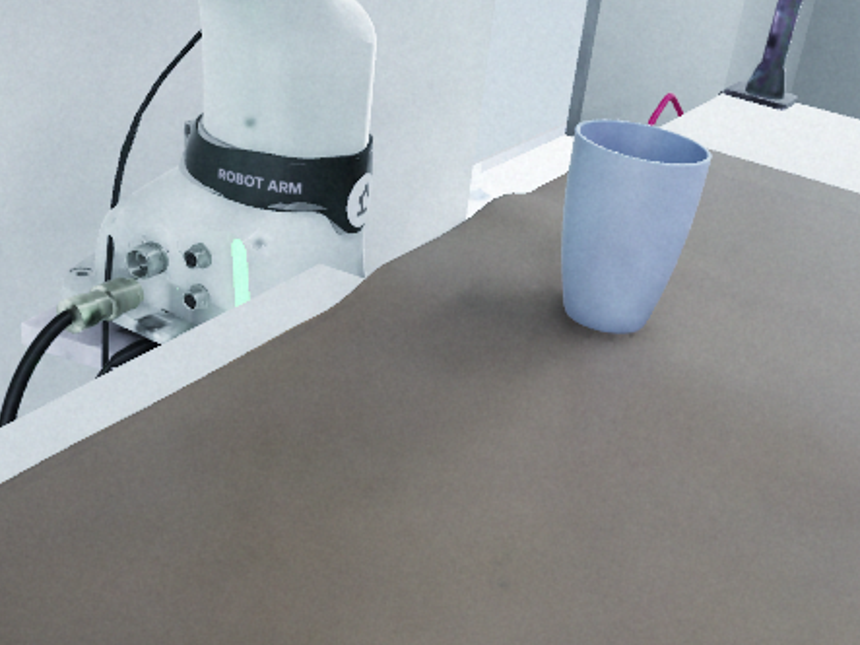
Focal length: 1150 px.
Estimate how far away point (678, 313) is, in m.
0.725
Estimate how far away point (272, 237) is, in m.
0.763
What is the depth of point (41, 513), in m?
0.464
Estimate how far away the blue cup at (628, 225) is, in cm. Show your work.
True size ≈ 12.5 cm
Edge pixels: (611, 332), (646, 124)
Size in pixels = √((646 − 611)² + (332 − 124)²) = 211 px
Distance = focal length × true size ÷ size in pixels = 1150 × 12.5 ÷ 211 = 68.1 cm
